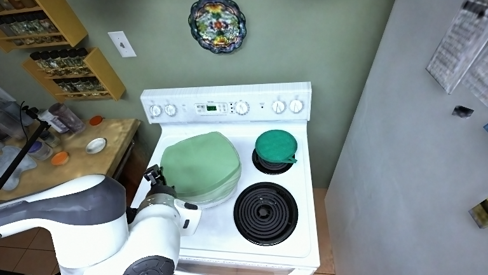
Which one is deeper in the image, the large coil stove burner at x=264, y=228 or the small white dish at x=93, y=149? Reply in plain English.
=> Between the small white dish at x=93, y=149 and the large coil stove burner at x=264, y=228, the object deeper in the scene is the small white dish.
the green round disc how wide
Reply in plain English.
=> Width-wise, the green round disc comes in at 19.2cm.
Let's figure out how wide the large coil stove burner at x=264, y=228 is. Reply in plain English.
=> The span of the large coil stove burner at x=264, y=228 from edge to edge is 18.7cm.
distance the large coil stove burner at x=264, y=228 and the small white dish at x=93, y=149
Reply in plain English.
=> Measured in 3D, the distance from the large coil stove burner at x=264, y=228 to the small white dish at x=93, y=149 is 99.2cm.
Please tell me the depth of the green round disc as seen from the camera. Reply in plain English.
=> Along the camera's viewing axis, the green round disc is 102.6cm out.
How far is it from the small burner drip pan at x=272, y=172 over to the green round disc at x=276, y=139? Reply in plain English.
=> Going straight from the small burner drip pan at x=272, y=172 to the green round disc at x=276, y=139 covers 16.6cm.
